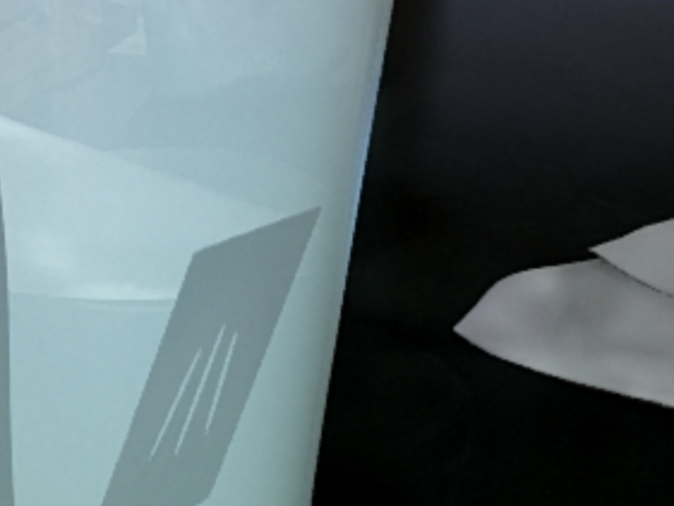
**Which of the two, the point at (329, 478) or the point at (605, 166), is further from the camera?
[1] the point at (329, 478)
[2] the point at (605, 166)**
[2]

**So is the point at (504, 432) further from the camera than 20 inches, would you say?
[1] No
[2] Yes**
[2]

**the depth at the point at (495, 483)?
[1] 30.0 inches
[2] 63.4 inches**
[1]

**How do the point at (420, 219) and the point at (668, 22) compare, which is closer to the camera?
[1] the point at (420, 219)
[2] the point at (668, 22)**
[1]

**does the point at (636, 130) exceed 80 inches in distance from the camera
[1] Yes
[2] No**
[2]

